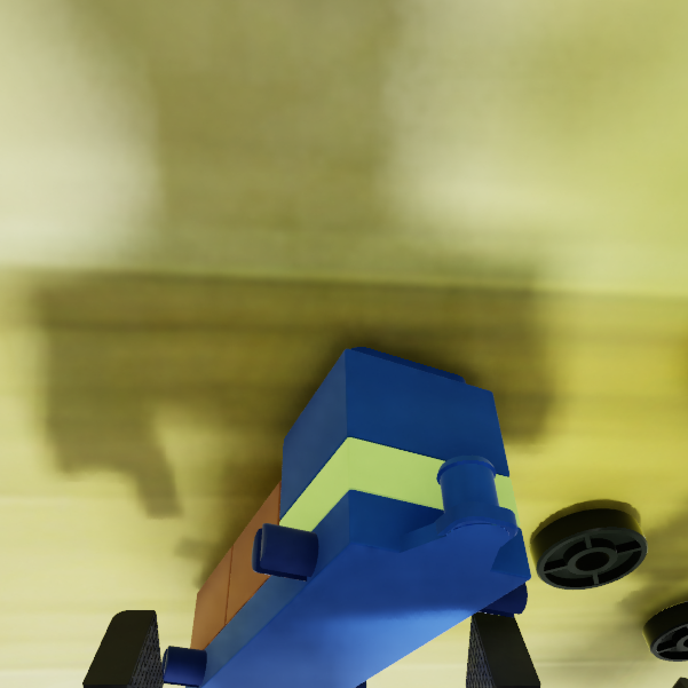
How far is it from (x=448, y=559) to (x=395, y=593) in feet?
0.046

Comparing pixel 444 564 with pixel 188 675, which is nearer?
pixel 444 564

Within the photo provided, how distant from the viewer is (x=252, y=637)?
0.387 ft

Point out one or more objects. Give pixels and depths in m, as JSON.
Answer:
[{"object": "black wheel", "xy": [669, 642], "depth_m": 0.197}]

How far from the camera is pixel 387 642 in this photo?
0.120m

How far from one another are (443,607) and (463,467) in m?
0.029

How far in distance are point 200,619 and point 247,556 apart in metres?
0.035

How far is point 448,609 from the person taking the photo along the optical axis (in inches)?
4.28

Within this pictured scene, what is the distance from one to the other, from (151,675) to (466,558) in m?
0.066

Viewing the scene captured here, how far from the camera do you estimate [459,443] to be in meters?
0.112

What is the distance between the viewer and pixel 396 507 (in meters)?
0.097

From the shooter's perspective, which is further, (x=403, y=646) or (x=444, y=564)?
(x=403, y=646)

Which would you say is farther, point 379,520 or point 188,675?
point 188,675

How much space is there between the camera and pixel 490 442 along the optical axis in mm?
115

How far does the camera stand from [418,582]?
100mm

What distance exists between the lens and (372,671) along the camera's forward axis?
13.3 centimetres

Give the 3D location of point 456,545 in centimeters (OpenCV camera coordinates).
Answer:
(1.5, 2.8, 9.1)

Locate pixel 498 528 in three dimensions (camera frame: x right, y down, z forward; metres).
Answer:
(0.020, 0.024, 0.088)
